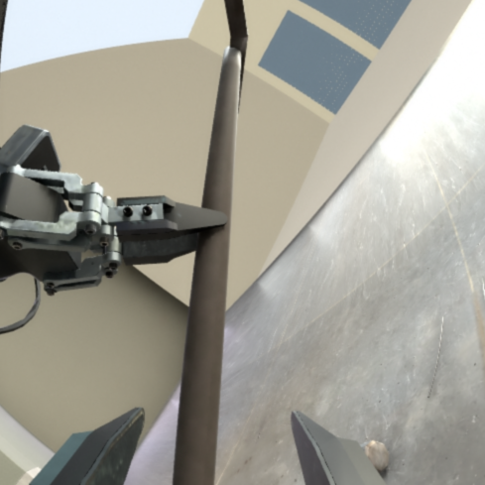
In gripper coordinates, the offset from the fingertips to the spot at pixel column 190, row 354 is 0.5 inches left, 0.6 inches up and 1.3 inches forward.
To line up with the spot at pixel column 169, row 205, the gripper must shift left.
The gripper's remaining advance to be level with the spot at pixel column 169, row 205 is 2.3 inches.
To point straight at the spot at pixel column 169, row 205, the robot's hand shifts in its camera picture up.
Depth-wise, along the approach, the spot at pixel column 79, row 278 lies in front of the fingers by 2.6 inches.
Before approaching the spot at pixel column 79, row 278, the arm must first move 3.3 inches left and 1.7 inches up.
